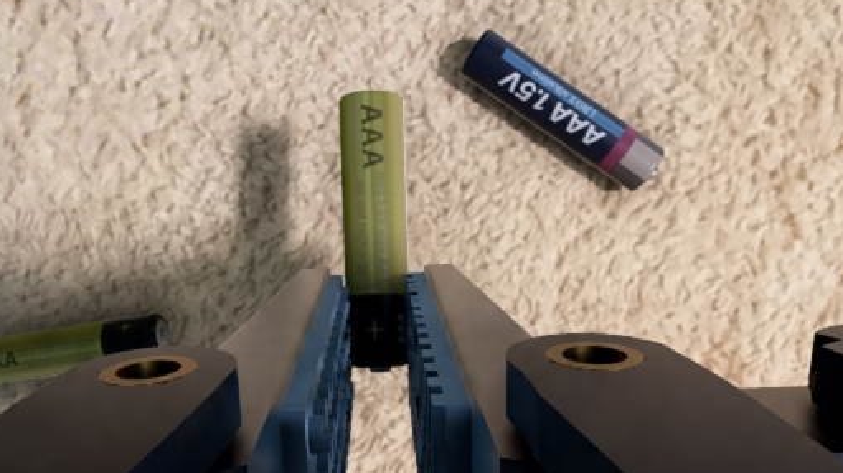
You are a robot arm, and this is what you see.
Q1. How far should you strafe to line up with the dark blue battery at pixel [602, 149] in cm?
A1. right: 4.4 cm

Q2. What is the remaining forward travel for the fingers to reach the dark blue battery at pixel [602, 149] in cm?
A2. about 3.5 cm

Q3. Tell me the up/down offset of the dark blue battery at pixel [602, 149] relative to the end effector's line of sight in the wrist image. (Unit: cm)
A3. up: 3.0 cm

